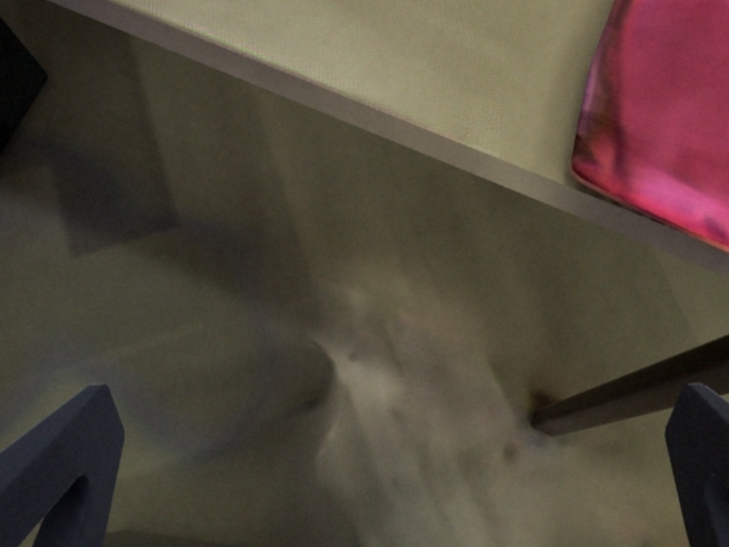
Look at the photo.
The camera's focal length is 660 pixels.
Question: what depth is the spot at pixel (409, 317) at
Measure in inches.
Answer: 41.8

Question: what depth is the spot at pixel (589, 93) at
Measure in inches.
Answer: 12.1

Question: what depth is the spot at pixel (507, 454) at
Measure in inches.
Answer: 39.2

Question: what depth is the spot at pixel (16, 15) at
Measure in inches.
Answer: 49.2

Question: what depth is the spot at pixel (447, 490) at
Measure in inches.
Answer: 38.7

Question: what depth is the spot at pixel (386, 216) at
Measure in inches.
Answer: 43.9

